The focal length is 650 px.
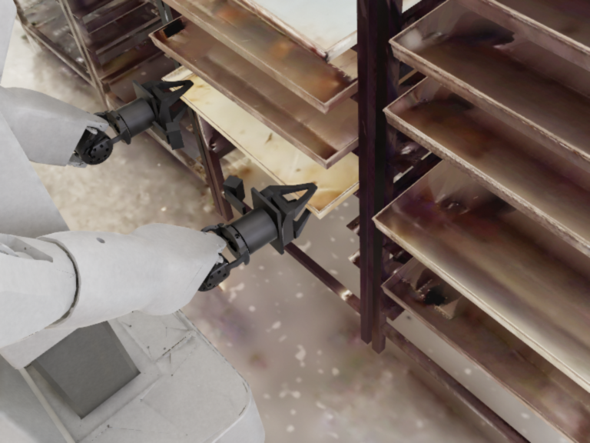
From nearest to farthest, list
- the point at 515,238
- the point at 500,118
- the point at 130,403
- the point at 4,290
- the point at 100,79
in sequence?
the point at 4,290
the point at 500,118
the point at 515,238
the point at 130,403
the point at 100,79

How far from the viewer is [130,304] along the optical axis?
0.738m

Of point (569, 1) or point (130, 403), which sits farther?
point (130, 403)

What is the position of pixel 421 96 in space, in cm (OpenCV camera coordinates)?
(16.3, -16.1, 83.8)

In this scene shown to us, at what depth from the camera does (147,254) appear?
764 mm

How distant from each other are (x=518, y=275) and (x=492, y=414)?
0.386 m

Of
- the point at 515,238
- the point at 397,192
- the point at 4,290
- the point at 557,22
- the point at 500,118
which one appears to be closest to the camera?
the point at 4,290

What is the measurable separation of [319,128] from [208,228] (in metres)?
0.231

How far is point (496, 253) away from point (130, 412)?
65.1 centimetres

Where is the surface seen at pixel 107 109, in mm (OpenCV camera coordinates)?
(-551, -328, 1906)

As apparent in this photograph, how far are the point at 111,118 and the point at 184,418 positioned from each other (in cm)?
53.7

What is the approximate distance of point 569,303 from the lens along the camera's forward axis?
869mm

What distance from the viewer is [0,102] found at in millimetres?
969

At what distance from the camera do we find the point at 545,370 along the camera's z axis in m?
1.031

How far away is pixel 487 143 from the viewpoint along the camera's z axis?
30.89 inches

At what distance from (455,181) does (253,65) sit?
393 millimetres

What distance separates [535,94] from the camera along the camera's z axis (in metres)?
0.692

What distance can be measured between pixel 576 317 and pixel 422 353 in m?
0.439

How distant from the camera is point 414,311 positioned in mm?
1089

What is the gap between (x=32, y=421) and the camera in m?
0.948

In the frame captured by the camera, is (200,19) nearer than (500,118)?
No

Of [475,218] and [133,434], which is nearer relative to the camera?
[475,218]

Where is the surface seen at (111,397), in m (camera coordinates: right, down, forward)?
(-0.316, 0.303, 1.121)
